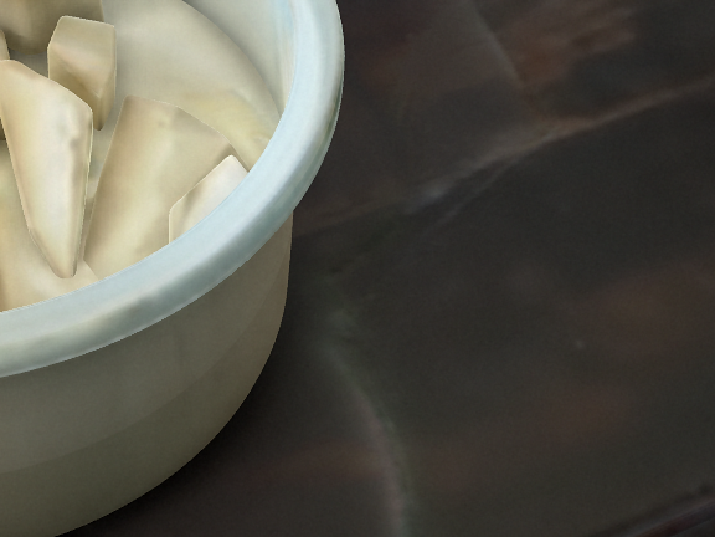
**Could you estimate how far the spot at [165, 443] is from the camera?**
19.7 in.

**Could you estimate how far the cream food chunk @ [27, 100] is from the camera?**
20.2 in.

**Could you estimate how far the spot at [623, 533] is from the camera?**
20.6 in.

